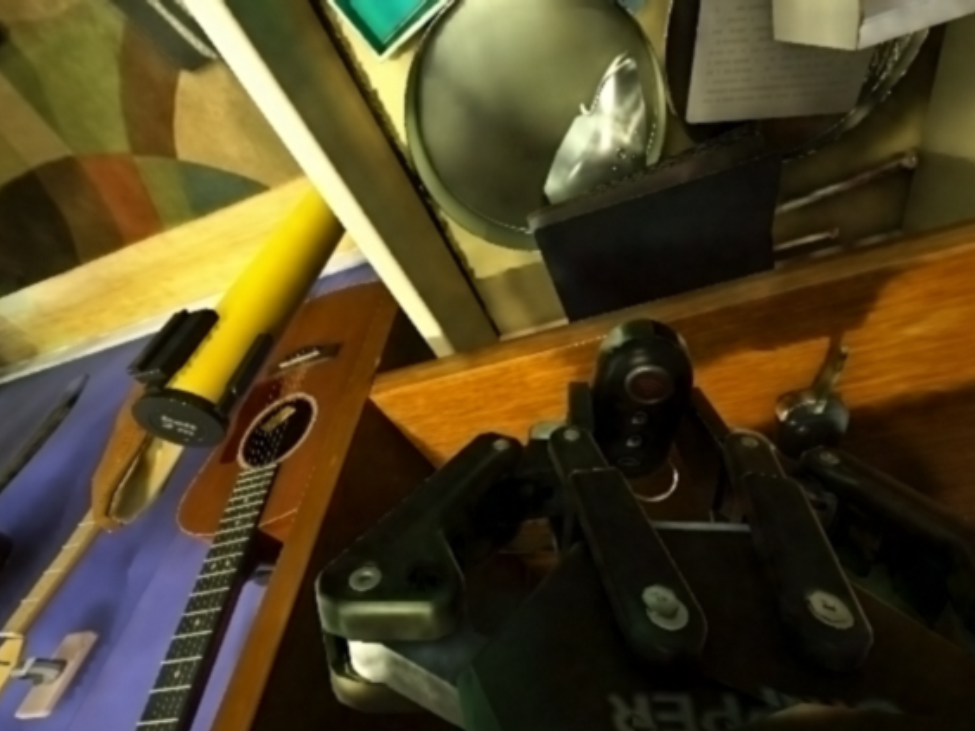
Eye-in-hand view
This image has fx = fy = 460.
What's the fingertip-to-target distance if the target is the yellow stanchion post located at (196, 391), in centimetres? Approx. 36.9 centimetres
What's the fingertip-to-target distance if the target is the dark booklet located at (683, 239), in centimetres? Approx. 12.4 centimetres
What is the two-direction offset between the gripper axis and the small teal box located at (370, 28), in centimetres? 11.5 centimetres to the left, 14.3 centimetres up
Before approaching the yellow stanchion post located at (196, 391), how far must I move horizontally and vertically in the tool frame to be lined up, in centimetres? 31.1 centimetres to the left, 7.8 centimetres down
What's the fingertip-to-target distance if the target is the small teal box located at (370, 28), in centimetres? Approx. 21.4 centimetres
